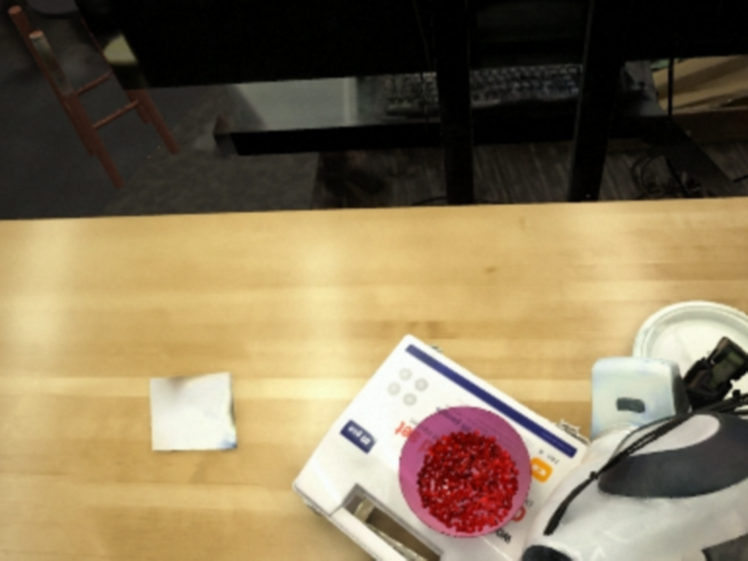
Measure the width of the pink bowl near 513,441 from the image. -> Just about 4.7 inches.
Ignore everything else; how wide is the white paper near 211,415? -> 3.9 inches or so.
